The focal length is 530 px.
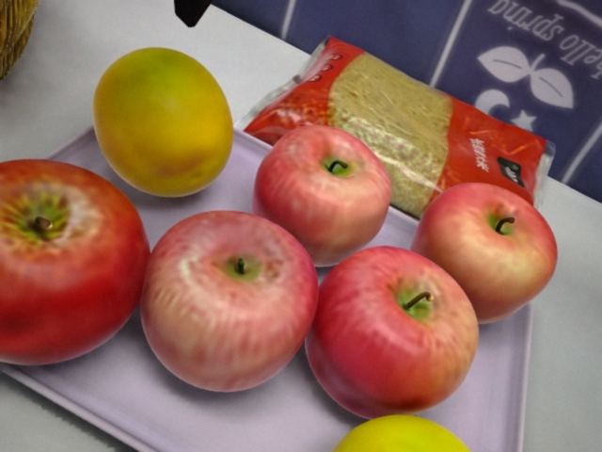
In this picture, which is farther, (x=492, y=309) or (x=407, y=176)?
(x=407, y=176)

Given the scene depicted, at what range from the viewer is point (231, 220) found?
0.238m

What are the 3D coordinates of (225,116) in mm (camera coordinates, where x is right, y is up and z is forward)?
(-43, 62, 297)

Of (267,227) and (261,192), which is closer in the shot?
(267,227)

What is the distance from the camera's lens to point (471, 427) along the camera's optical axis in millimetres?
278

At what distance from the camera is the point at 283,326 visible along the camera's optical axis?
0.705ft

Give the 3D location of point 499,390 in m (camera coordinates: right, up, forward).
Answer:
(0.112, -0.093, 0.296)

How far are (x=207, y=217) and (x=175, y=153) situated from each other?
2.32 inches

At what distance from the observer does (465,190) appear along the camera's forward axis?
0.304 m

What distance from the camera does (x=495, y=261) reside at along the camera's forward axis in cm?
27.4

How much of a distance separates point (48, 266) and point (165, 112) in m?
0.112

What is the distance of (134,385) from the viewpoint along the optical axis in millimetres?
239

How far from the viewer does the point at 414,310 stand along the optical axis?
0.808ft

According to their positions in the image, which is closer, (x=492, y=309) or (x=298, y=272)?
(x=298, y=272)

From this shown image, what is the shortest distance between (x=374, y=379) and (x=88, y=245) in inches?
5.08

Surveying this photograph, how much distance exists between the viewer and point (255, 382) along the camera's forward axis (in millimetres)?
228

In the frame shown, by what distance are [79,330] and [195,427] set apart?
7.0 cm
